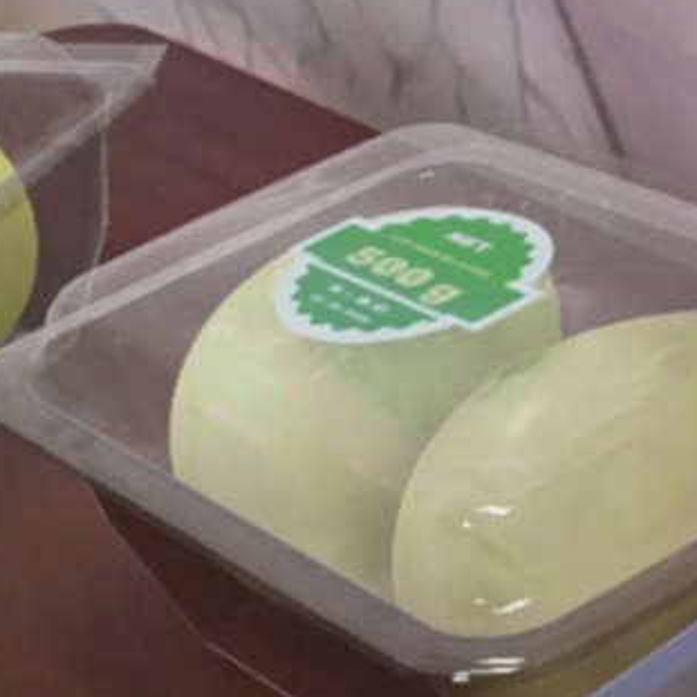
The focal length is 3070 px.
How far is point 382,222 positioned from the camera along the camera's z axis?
1.851 feet

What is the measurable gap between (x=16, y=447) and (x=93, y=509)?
4.2 centimetres

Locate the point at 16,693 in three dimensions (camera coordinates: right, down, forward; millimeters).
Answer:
(-65, 68, 601)

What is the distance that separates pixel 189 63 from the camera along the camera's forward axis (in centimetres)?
89.6

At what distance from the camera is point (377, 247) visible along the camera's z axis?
55.5cm

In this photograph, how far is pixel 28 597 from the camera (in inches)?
24.97

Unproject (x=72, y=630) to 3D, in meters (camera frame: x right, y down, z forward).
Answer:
(-0.056, 0.057, 0.618)

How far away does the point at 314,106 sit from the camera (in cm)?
84.5

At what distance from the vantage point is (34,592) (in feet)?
2.085

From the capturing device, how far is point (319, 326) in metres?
0.533

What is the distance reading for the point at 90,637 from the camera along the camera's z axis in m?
0.614

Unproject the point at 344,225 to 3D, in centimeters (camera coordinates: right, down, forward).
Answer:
(-0.1, -2.3, 56.7)

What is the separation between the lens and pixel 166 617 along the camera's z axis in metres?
0.615
